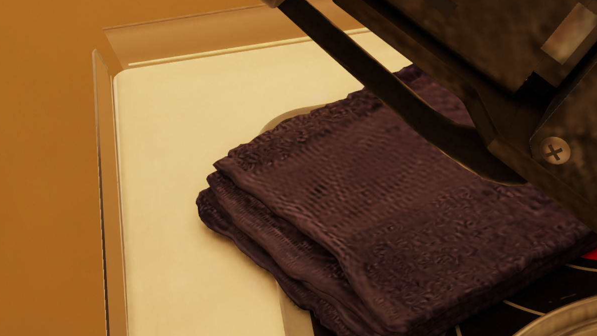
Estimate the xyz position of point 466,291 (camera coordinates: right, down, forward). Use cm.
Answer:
(4.7, 3.5, 50.6)

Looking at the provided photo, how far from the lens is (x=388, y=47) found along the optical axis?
64.7 cm

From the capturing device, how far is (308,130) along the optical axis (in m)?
0.580

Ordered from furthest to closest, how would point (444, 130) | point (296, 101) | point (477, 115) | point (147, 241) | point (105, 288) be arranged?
1. point (296, 101)
2. point (147, 241)
3. point (105, 288)
4. point (444, 130)
5. point (477, 115)

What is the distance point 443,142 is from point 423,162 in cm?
30.7

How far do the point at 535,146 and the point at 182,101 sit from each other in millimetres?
420

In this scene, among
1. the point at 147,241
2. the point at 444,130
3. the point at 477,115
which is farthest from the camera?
the point at 147,241

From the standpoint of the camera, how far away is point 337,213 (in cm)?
54.3

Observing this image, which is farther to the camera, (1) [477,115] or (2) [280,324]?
(2) [280,324]

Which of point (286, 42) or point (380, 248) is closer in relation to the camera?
point (380, 248)

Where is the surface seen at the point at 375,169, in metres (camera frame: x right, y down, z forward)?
(0.024, 0.000, 0.560)

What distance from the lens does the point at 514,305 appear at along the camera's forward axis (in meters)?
0.519

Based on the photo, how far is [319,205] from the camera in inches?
21.58

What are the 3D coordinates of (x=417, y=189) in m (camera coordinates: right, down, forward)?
(0.036, 0.007, 0.548)

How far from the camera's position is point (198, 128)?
62.0cm

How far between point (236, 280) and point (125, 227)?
1.92 inches

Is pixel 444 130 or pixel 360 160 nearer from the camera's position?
pixel 444 130

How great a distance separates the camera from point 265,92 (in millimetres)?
633

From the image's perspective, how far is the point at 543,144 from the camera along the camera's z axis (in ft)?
0.720

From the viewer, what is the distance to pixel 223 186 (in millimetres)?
566

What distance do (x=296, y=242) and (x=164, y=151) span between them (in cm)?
8.9

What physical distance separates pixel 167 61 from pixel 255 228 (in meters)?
0.129

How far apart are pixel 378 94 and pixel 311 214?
0.948 feet
